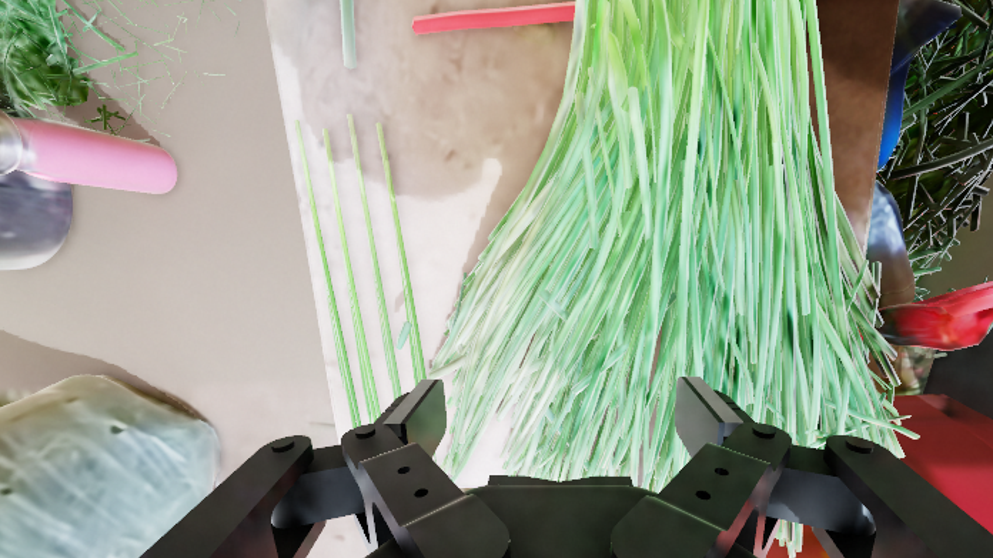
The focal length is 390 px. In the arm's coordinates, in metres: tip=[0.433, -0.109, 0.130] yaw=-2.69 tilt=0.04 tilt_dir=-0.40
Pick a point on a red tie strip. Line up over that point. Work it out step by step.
Red tie strip: pixel (535, 17)
Going straight down, the gripper lands at: (562, 319)
Offset right in the image ≈ -0.015 m
Offset up in the image ≈ 0.206 m
Image right, in the arm's axes = (cos(yaw), sin(yaw)) = (cos(-2.69), sin(-2.69)) = (-0.900, -0.436)
Image up, in the arm's axes = (-sin(yaw), cos(yaw)) = (0.436, -0.900)
Move = offset right × image right + offset up × image up = -0.015 × (-0.900, -0.436) + 0.206 × (0.436, -0.900) = (0.103, -0.179) m
Target = tip + move = (0.433, -0.109) + (0.103, -0.179) = (0.536, -0.288) m
Distance to move = √(0.103² + (-0.179)²) = 0.207 m
Lined up to begin with (within 0.02 m)? 0.207 ≥ 0.02, so no
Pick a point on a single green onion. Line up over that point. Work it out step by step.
Single green onion: pixel (395, 391)
Going straight down, the gripper lands at: (562, 319)
Offset right in the image ≈ -0.145 m
Offset up in the image ≈ -0.067 m
Image right, in the arm's axes = (cos(yaw), sin(yaw)) = (cos(-2.69), sin(-2.69)) = (-0.900, -0.436)
Image up, in the arm's axes = (-sin(yaw), cos(yaw)) = (0.436, -0.900)
Move = offset right × image right + offset up × image up = -0.145 × (-0.900, -0.436) + (-0.067) × (0.436, -0.900) = (0.101, 0.124) m
Target = tip + move = (0.433, -0.109) + (0.101, 0.124) = (0.534, 0.015) m
Distance to move = √(0.101² + 0.124²) = 0.160 m
Lined up to begin with (within 0.02 m)? 0.160 ≥ 0.02, so no
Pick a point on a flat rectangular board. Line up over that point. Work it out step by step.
Flat rectangular board: pixel (478, 90)
Going straight down, the gripper lands at: (562, 319)
Offset right in the image ≈ -0.057 m
Offset up in the image ≈ 0.164 m
Image right, in the arm's axes = (cos(yaw), sin(yaw)) = (cos(-2.69), sin(-2.69)) = (-0.900, -0.436)
Image up, in the arm's axes = (-sin(yaw), cos(yaw)) = (0.436, -0.900)
Move = offset right × image right + offset up × image up = -0.057 × (-0.900, -0.436) + 0.164 × (0.436, -0.900) = (0.123, -0.123) m
Target = tip + move = (0.433, -0.109) + (0.123, -0.123) = (0.556, -0.232) m
Distance to move = √(0.123² + (-0.123)²) = 0.174 m
Lined up to begin with (within 0.02 m)? 0.174 ≥ 0.02, so no
